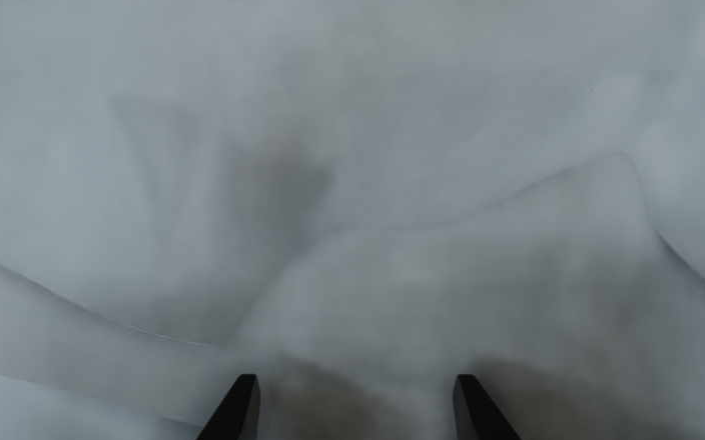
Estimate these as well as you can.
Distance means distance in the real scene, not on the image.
Please estimate how far the spot at pixel (139, 97) lies from the spot at pixel (55, 24). ~28 mm.
does the camera sit more than 60 mm from the spot at pixel (139, 97) Yes.
Estimate how far from the lens the spot at pixel (616, 228) is. ~125 mm.
How far is the spot at pixel (616, 228) from the spot at pixel (365, 199)? ~70 mm.
Find the real distance, not the image one, between the spot at pixel (519, 383) and the spot at pixel (243, 105). ~102 mm.
How much distance separates the camera from the spot at pixel (55, 24)? ~110 mm.
